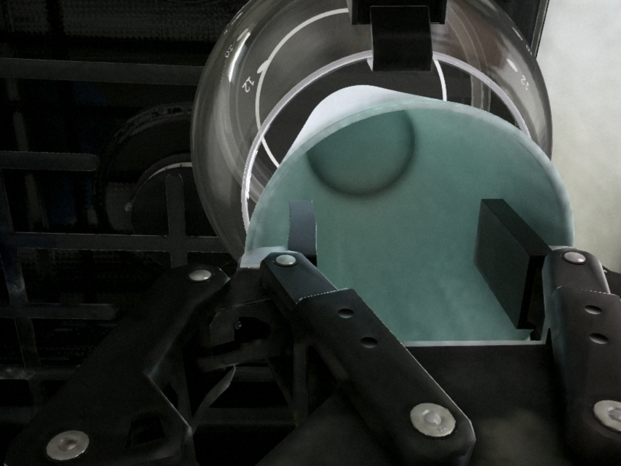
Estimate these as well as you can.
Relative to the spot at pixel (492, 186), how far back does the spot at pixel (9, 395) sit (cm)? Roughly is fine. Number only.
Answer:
25
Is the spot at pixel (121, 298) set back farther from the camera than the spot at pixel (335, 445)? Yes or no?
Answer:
yes
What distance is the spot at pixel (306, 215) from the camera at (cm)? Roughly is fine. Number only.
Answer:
15
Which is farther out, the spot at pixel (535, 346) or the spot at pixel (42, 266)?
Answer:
spot at pixel (42, 266)
